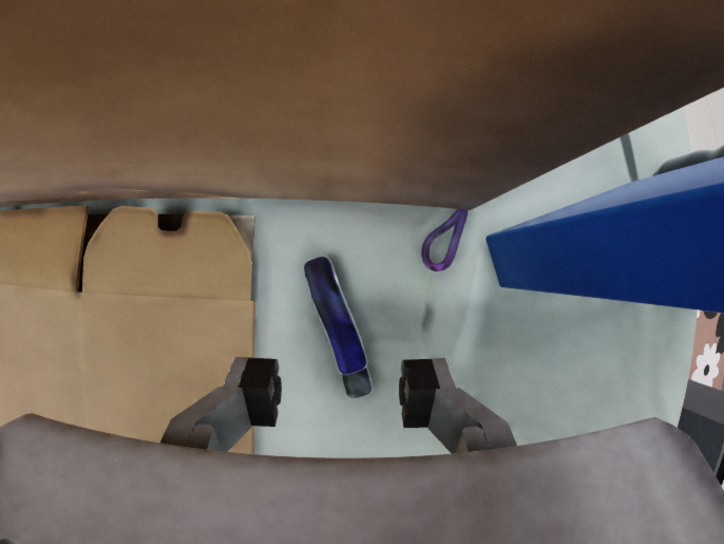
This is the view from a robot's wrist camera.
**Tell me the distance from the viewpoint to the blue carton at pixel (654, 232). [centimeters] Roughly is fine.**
8 cm.

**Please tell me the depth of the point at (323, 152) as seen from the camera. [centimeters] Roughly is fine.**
12 cm.

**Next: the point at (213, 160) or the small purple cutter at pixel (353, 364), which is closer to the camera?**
The point at (213, 160).

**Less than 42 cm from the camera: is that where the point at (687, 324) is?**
Yes.

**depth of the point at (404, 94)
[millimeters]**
77 mm.

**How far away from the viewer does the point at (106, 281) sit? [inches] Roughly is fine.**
7 in.

